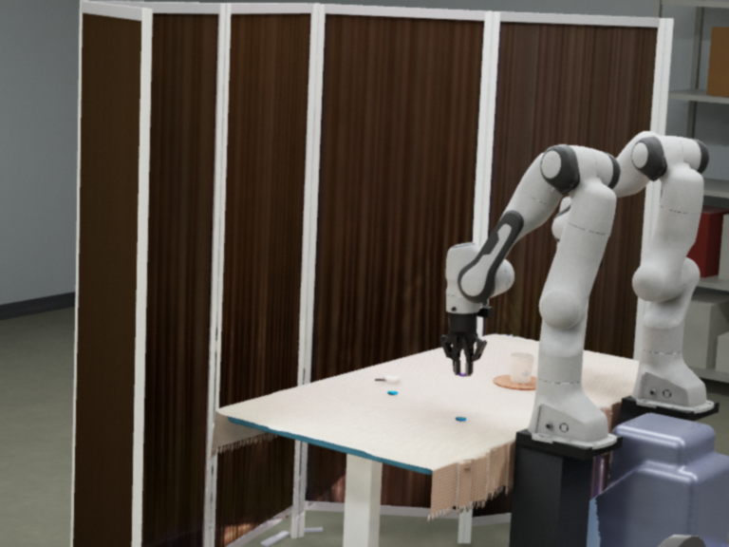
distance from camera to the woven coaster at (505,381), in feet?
15.5
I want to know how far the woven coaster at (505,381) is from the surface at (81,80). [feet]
4.7
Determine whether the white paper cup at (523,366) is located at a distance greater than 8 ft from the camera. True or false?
true
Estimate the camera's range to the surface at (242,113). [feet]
16.2
